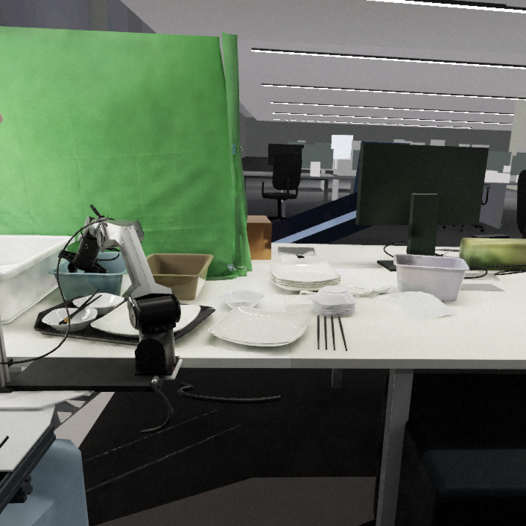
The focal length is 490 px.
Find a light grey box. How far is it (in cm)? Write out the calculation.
Pixel: (437, 270)
Edges: (397, 275), (463, 280)
Size in the image = √((463 − 397)² + (280 − 275)²) = 66 px
True size ≈ 21.4 cm
Depth = focal length × true size / size in the image = 490 × 21.4 / 66 = 158.9 cm
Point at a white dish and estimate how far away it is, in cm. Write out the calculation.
Pixel: (329, 294)
Edges: (312, 295), (352, 295)
Size in the image = 352 − 312 = 40 px
True size ≈ 12.0 cm
Depth = focal length × true size / size in the image = 490 × 12.0 / 40 = 147.0 cm
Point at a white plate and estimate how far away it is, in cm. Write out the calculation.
Pixel: (292, 274)
Edges: (271, 273), (337, 272)
Size in the image = √((337 − 271)² + (273 − 272)²) = 66 px
True size ≈ 23.8 cm
Depth = focal length × true size / size in the image = 490 × 23.8 / 66 = 176.7 cm
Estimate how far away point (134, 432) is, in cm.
214.2
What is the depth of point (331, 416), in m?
2.324
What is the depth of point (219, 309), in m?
1.477
